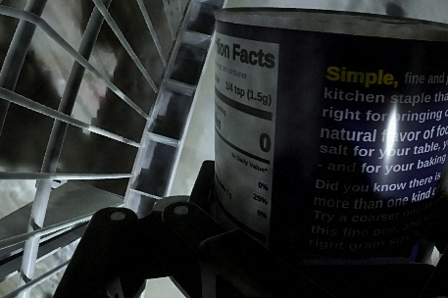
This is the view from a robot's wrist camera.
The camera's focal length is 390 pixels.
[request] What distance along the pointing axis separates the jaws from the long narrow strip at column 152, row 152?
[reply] 168 mm
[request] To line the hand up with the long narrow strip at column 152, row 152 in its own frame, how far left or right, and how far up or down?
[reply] Left by 126 mm, then down by 62 mm
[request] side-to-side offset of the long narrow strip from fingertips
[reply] Left by 126 mm
